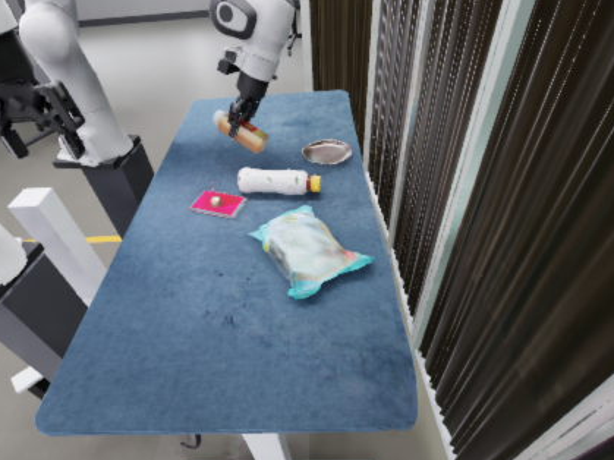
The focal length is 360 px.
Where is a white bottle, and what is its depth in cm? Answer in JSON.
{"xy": [282, 179], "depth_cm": 88.7}
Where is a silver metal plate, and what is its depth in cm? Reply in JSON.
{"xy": [327, 151], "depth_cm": 106.0}
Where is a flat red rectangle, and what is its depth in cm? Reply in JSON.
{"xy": [233, 201], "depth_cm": 91.5}
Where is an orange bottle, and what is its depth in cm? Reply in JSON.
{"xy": [257, 145], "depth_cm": 96.0}
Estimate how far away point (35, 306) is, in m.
0.82
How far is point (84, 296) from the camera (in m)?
1.19
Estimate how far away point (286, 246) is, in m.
0.75
